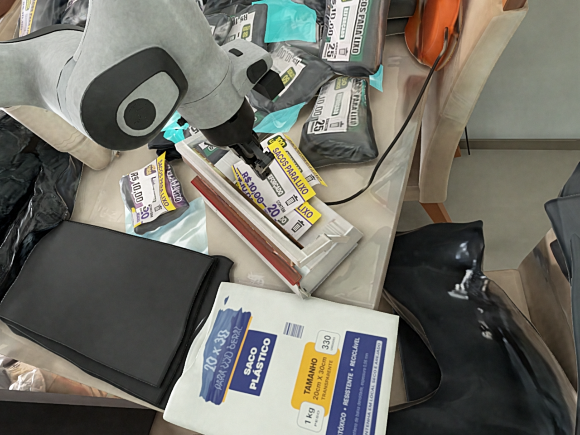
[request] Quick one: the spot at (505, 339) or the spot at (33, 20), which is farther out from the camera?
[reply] the spot at (33, 20)
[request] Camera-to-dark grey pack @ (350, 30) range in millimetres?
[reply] 717 millimetres
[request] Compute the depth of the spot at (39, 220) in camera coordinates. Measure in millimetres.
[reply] 866 millimetres
